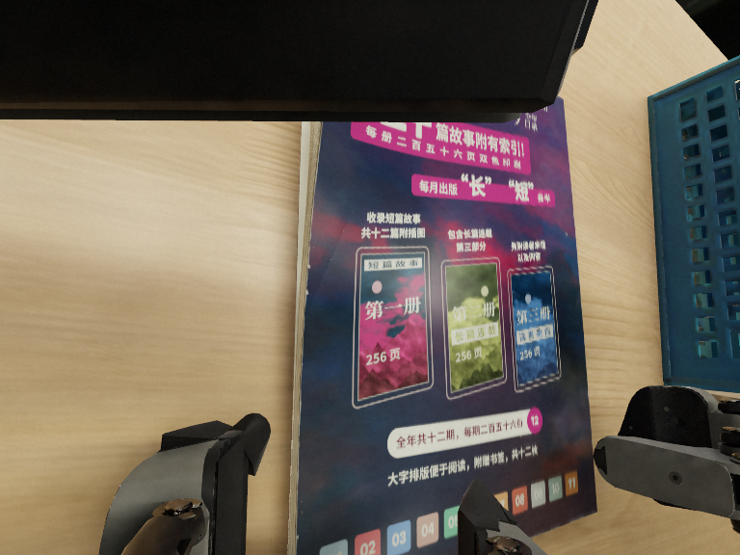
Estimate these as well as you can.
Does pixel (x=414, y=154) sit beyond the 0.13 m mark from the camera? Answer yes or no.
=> Yes
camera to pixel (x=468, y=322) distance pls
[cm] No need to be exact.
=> The camera is 19 cm from pixel (x=468, y=322).
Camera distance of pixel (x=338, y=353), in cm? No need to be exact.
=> Approximately 15 cm.
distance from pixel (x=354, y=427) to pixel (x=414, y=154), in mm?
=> approx 125 mm
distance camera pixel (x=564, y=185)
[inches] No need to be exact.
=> 10 in, roughly.
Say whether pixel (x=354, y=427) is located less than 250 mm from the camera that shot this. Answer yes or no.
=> Yes
